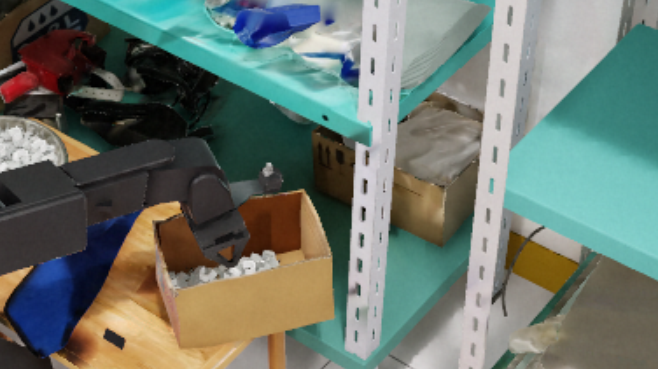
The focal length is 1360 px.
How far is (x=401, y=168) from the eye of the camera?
7.262 feet

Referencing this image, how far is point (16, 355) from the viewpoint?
6.396 ft

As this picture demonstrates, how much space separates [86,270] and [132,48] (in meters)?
0.68

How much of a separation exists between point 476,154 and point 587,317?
1.199 ft

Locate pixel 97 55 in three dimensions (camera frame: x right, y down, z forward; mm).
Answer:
(-416, -233, 2432)

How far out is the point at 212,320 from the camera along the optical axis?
1859 millimetres

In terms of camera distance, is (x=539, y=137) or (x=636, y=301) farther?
(x=636, y=301)

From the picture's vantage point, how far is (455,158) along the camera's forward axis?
2.21 m

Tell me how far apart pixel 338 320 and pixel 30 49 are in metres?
0.76

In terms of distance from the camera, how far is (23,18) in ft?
7.89

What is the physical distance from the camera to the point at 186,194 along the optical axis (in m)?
1.74

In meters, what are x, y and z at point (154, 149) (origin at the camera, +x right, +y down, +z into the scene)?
(-0.219, -0.044, 1.706)

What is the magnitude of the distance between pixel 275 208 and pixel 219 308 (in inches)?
7.48

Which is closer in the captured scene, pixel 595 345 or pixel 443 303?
pixel 595 345

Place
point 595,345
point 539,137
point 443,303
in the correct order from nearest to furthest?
point 539,137, point 595,345, point 443,303

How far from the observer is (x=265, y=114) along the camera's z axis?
245.5 cm

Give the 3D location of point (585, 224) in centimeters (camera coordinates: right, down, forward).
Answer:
(29.9, 4.7, 160.9)

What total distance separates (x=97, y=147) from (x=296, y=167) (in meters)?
0.36

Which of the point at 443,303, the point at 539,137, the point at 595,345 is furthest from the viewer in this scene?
the point at 443,303

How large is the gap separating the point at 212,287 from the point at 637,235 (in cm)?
56.6

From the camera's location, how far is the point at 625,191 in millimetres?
1650

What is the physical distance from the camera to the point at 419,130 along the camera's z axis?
2.23 meters
